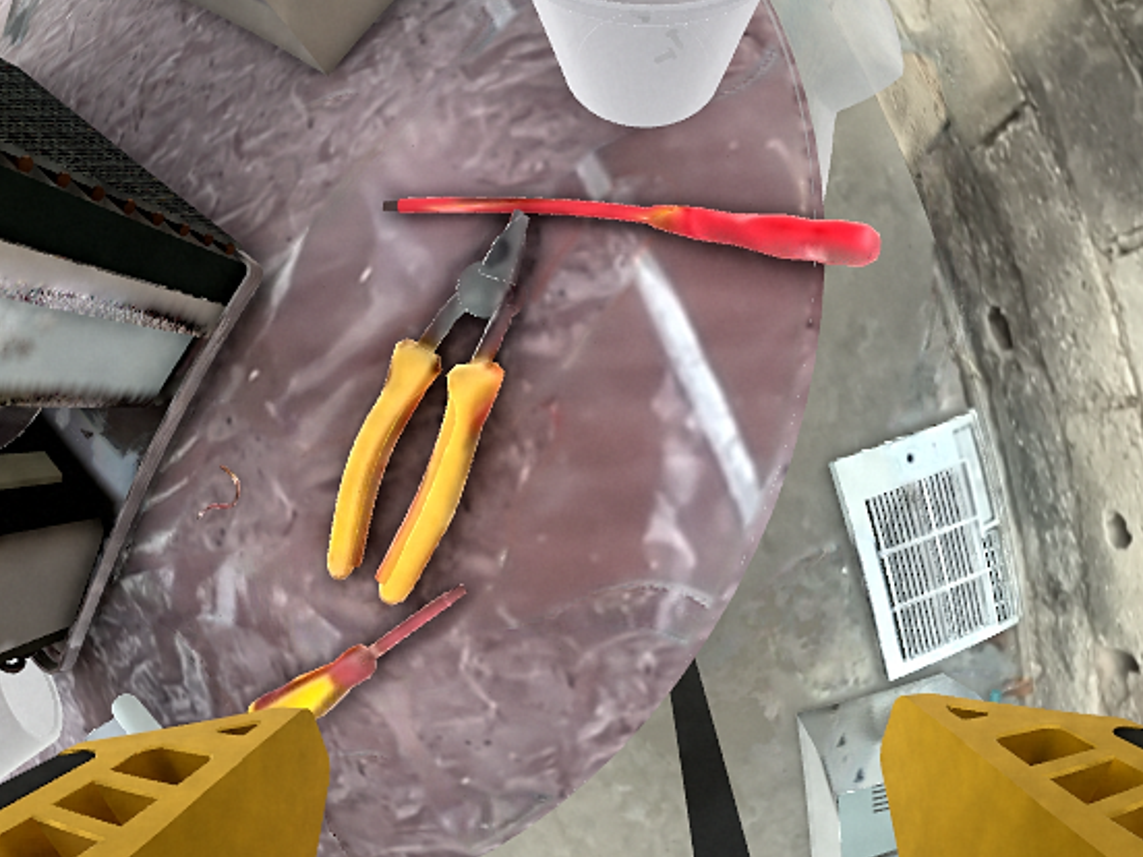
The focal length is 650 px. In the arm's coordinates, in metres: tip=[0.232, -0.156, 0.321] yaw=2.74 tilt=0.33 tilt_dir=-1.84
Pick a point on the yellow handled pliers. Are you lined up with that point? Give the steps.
Yellow handled pliers: at (487, 280)
Going straight down, the gripper lands at: (621, 520)
Error right in the image ~ -0.061 m
Error up in the image ~ 0.119 m
Image right, in the arm's axes = (cos(yaw), sin(yaw)) = (cos(2.74), sin(2.74)) = (-0.920, 0.391)
Image up, in the arm's axes = (-sin(yaw), cos(yaw)) = (-0.391, -0.920)
Move = error right * image right + error up * image up = -0.061 * (-0.920, 0.391) + 0.119 * (-0.391, -0.920) = (0.010, -0.133) m
Target = tip + move = (0.232, -0.156) + (0.010, -0.133) = (0.242, -0.289) m
Length of the move = sqrt(0.010**2 + (-0.133)**2) = 0.133 m
Lined up (within 0.02 m)? 0.133 >= 0.02, so no
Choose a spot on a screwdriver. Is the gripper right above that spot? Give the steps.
Screwdriver: at (326, 680)
Going straight down, the gripper lands at: (621, 520)
Error right in the image ~ -0.156 m
Error up in the image ~ -0.083 m
Image right, in the arm's axes = (cos(yaw), sin(yaw)) = (cos(2.74), sin(2.74)) = (-0.920, 0.391)
Image up, in the arm's axes = (-sin(yaw), cos(yaw)) = (-0.391, -0.920)
Move = error right * image right + error up * image up = -0.156 * (-0.920, 0.391) + (-0.083) * (-0.391, -0.920) = (0.176, 0.015) m
Target = tip + move = (0.232, -0.156) + (0.176, 0.015) = (0.408, -0.141) m
Length of the move = sqrt(0.176**2 + 0.015**2) = 0.177 m
Lined up (within 0.02 m)? 0.177 >= 0.02, so no
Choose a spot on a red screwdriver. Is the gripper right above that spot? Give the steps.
Red screwdriver: at (829, 251)
Going straight down, the gripper lands at: (621, 520)
Error right in the image ~ 0.105 m
Error up in the image ~ 0.129 m
Image right, in the arm's axes = (cos(yaw), sin(yaw)) = (cos(2.74), sin(2.74)) = (-0.920, 0.391)
Image up, in the arm's axes = (-sin(yaw), cos(yaw)) = (-0.391, -0.920)
Move = error right * image right + error up * image up = 0.105 * (-0.920, 0.391) + 0.129 * (-0.391, -0.920) = (-0.147, -0.078) m
Target = tip + move = (0.232, -0.156) + (-0.147, -0.078) = (0.085, -0.234) m
Length of the move = sqrt((-0.147)**2 + (-0.078)**2) = 0.166 m
Lined up (within 0.02 m)? 0.166 >= 0.02, so no
